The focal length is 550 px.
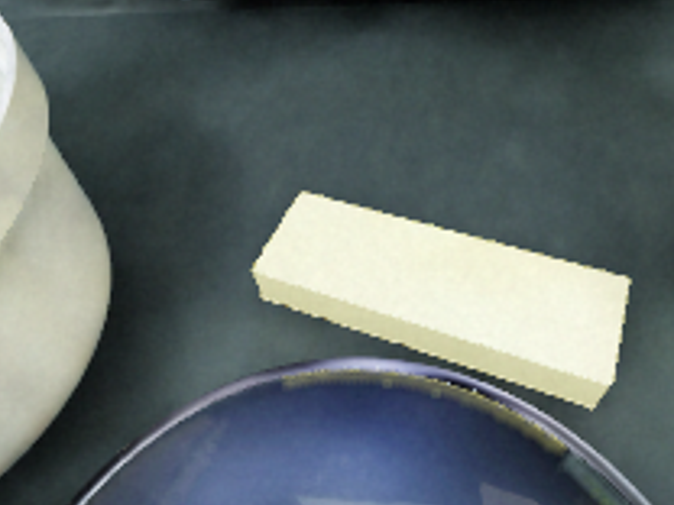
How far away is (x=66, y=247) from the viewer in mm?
109

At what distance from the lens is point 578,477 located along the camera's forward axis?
0.299ft

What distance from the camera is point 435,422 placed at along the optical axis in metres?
0.10

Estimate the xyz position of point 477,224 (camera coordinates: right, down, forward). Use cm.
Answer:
(3.7, -0.7, 14.1)

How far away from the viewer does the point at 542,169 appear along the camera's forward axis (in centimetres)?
15.1

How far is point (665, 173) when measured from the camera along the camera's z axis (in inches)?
5.74

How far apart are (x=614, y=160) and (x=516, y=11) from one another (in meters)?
0.08

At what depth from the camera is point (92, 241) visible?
12.2 cm

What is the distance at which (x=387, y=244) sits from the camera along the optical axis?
0.12 metres

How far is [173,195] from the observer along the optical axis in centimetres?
15.8

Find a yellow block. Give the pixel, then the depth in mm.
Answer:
(477, 322), 109 mm

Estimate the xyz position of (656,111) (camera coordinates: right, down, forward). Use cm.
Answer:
(9.4, -4.1, 16.1)
